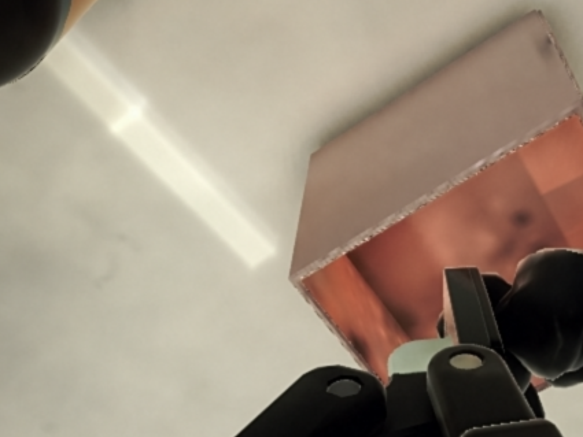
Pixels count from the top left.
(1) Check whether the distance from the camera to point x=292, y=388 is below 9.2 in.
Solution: yep
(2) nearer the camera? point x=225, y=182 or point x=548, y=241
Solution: point x=548, y=241
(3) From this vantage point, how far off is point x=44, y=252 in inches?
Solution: 11.0 in
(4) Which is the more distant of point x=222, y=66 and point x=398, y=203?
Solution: point x=222, y=66
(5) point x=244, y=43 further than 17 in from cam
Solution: nope
